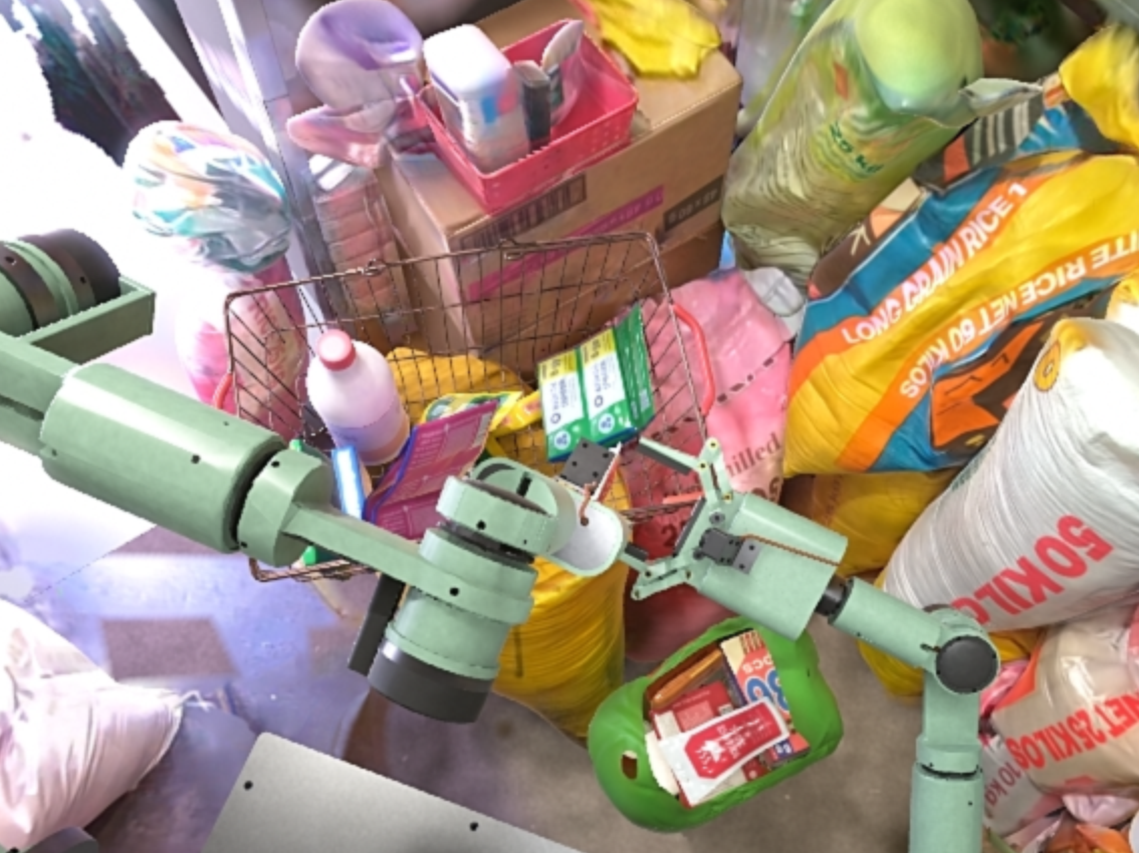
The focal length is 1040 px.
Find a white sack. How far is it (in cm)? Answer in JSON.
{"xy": [1093, 500], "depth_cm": 96.0}
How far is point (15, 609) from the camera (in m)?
1.406
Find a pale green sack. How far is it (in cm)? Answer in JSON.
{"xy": [852, 125], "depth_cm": 105.6}
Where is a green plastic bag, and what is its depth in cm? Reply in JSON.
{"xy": [613, 735], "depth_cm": 125.0}
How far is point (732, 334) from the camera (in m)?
1.372
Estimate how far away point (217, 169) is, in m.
1.154
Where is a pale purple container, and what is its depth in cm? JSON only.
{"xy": [370, 39], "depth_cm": 101.4}
